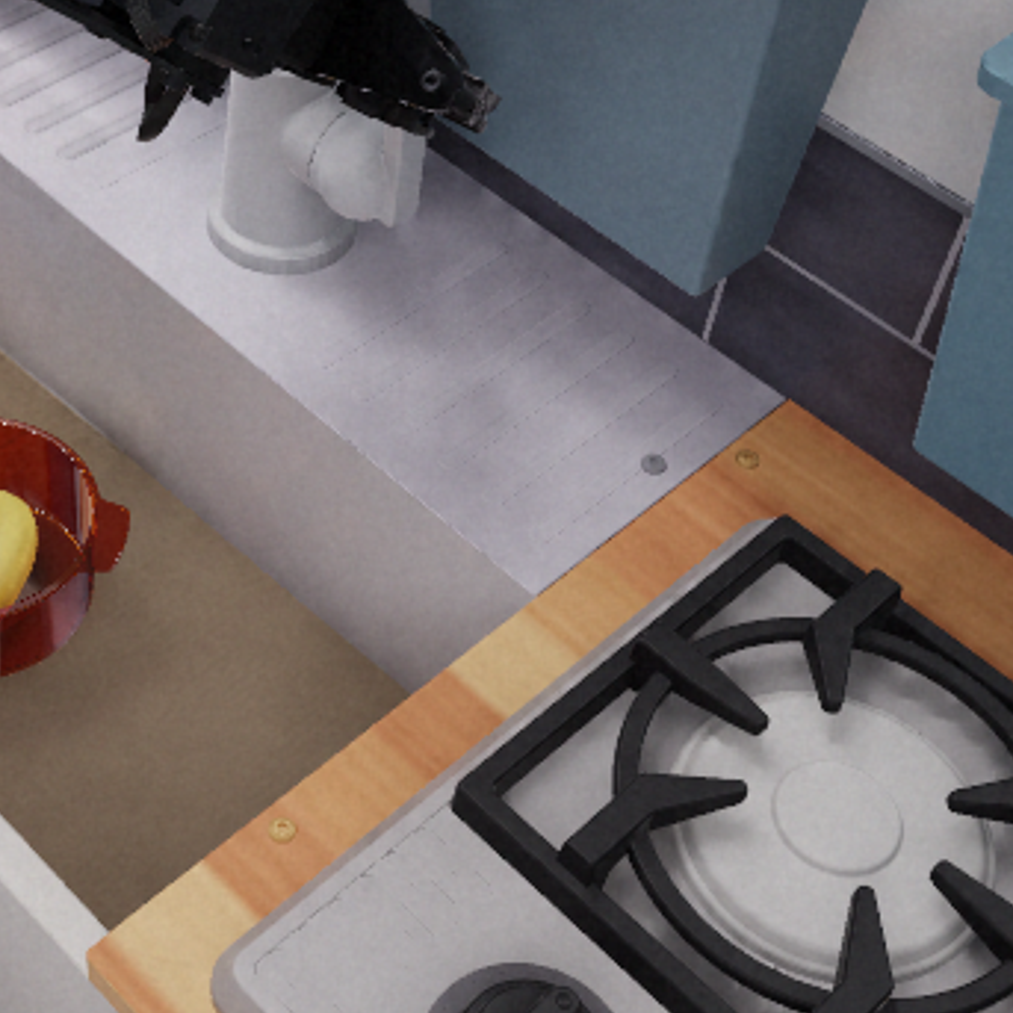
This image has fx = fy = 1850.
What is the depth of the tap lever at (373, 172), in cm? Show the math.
Real span ≈ 3.3 cm
Opposite edges: (316, 150), (419, 190)
Span in the image = √((419 − 316)² + (190 − 150)²) = 110 px
Distance = focal length × real span / span in the image = 1850 × 3.3 / 110 = 55.5 cm
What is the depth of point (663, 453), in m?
0.55
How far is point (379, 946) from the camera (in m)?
0.43
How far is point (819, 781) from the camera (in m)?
0.46
